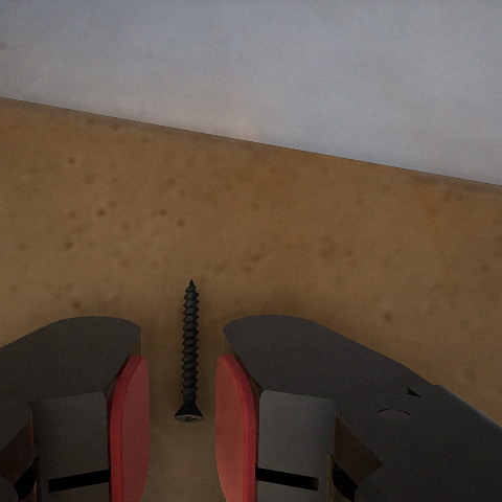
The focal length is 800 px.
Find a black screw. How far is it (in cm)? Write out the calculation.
Location: (187, 391)
Edges: (188, 286), (188, 422)
Apparent span = 422 - 286 = 136 px
Real span ≈ 4.0 cm
Distance from the camera = focal length × real span / apparent span = 800 × 4.0 / 136 = 23.5 cm
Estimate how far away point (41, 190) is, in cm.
25.5
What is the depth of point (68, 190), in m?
0.254
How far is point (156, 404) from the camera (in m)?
0.228
